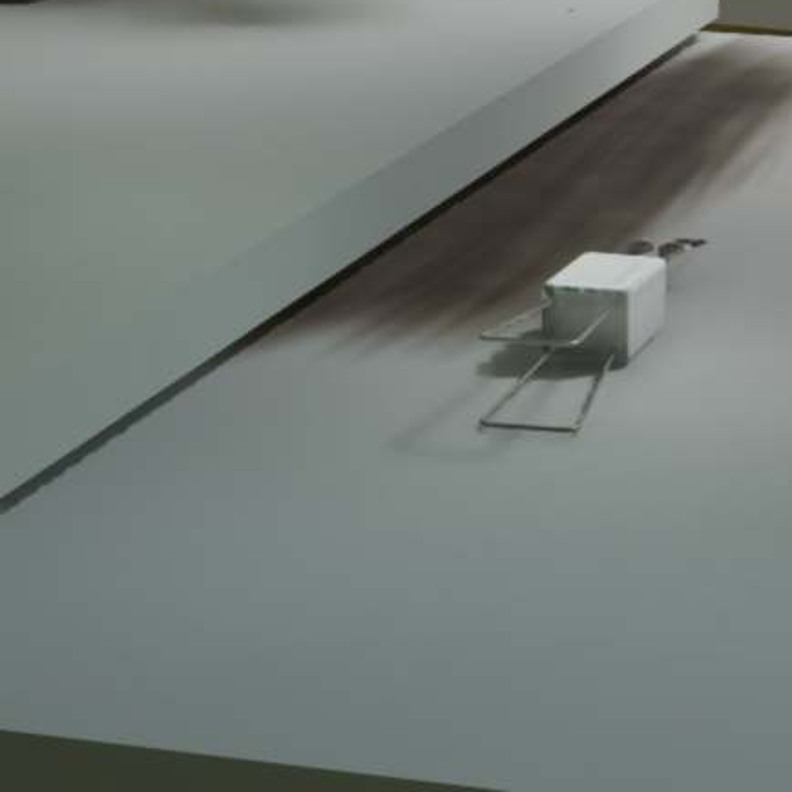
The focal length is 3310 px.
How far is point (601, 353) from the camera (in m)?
0.694
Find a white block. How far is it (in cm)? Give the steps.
Pixel: (634, 302)
Endpoints: (542, 288), (627, 359)
Span in pixels = √((627 - 542)² + (359 - 288)²) = 111 px
True span ≈ 2.3 cm
Depth = focal length · true span / span in pixels = 3310 · 2.3 / 111 = 68.6 cm
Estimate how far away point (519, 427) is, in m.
0.646
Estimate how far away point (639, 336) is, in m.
0.702
